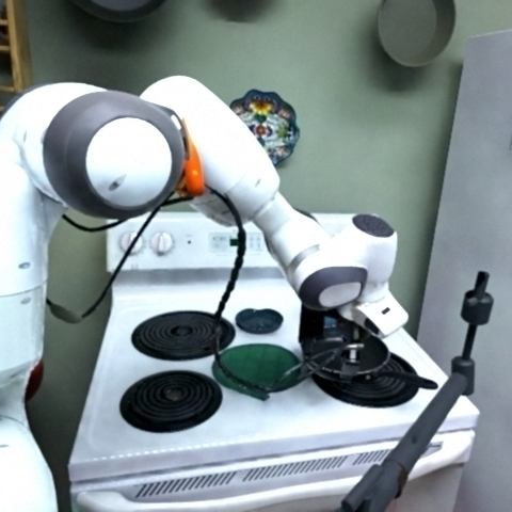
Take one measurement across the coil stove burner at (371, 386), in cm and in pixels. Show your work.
Real span: about 15.1 cm
Opposite edges: (332, 386), (402, 386)
Span in pixels = 402 - 332 = 70 px
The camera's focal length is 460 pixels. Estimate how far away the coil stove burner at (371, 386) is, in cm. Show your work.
Depth = focal length * real span / span in pixels = 460 * 15.1 / 70 = 99.2 cm
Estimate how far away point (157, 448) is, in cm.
76.3
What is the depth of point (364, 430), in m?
0.859
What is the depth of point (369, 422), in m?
0.865
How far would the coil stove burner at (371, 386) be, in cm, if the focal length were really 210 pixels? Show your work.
Depth = focal length * real span / span in pixels = 210 * 15.1 / 70 = 45.3 cm
